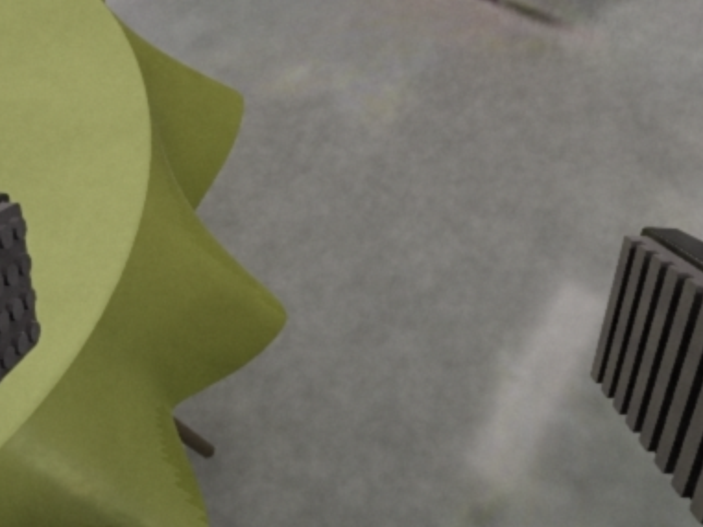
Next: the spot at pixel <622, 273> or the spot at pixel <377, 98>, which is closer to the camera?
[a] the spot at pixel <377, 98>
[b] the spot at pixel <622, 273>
b
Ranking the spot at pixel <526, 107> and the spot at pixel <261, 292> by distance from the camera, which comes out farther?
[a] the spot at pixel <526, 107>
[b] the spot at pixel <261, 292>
a
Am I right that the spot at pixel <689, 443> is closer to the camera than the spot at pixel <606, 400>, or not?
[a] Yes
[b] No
a
